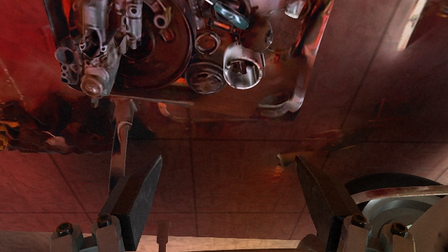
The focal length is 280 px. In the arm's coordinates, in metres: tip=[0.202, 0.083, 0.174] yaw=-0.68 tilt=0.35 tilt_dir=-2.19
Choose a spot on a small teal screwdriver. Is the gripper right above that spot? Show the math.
Small teal screwdriver: pixel (239, 21)
Going straight down, the gripper lands at: (222, 14)
Gap right in the picture ≈ 0.020 m
Gap up in the picture ≈ -0.007 m
Picture right, in the arm's axes = (cos(yaw), sin(yaw)) = (cos(-0.68), sin(-0.68)) = (0.778, -0.629)
Picture up, in the arm's axes = (-sin(yaw), cos(yaw)) = (0.629, 0.778)
Move = gap right · picture right + gap up · picture up = 0.020 · (0.778, -0.629) + (-0.007) · (0.629, 0.778) = (0.011, -0.018) m
Target = tip + move = (0.202, 0.083) + (0.011, -0.018) = (0.213, 0.065) m
Length of the move = √(0.011² + (-0.018)²) = 0.021 m
Lined up (within 0.02 m)? 0.021 ≥ 0.02, so no
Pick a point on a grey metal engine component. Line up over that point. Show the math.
Grey metal engine component: pixel (96, 17)
Going straight down, the gripper lands at: (222, 14)
Gap right in the picture ≈ -0.136 m
Gap up in the picture ≈ 0.009 m
Picture right, in the arm's axes = (cos(yaw), sin(yaw)) = (cos(-0.68), sin(-0.68)) = (0.778, -0.629)
Picture up, in the arm's axes = (-sin(yaw), cos(yaw)) = (0.629, 0.778)
Move = gap right · picture right + gap up · picture up = -0.136 · (0.778, -0.629) + 0.009 · (0.629, 0.778) = (-0.100, 0.093) m
Target = tip + move = (0.202, 0.083) + (-0.100, 0.093) = (0.102, 0.176) m
Length of the move = √((-0.100)² + 0.093²) = 0.137 m
Lined up before moving (within 0.02 m)? 0.137 ≥ 0.02, so no
